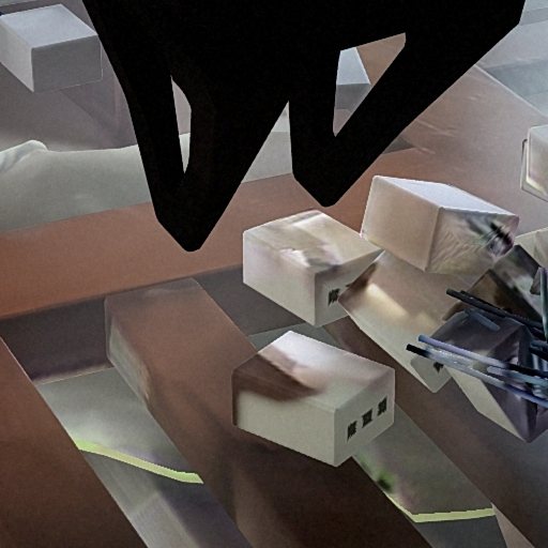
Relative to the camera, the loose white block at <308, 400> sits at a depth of five hundred twenty-six millimetres.
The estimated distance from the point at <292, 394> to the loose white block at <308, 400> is five millimetres.
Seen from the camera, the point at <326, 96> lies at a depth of five hundred thirty-three millimetres.
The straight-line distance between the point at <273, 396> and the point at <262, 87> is one hundred four millimetres.
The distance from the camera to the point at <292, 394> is five hundred twenty-nine millimetres.
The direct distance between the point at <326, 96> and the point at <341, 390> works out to seventy millimetres.
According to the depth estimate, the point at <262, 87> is four hundred fifty-three millimetres from the camera.
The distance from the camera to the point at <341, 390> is five hundred thirty millimetres.
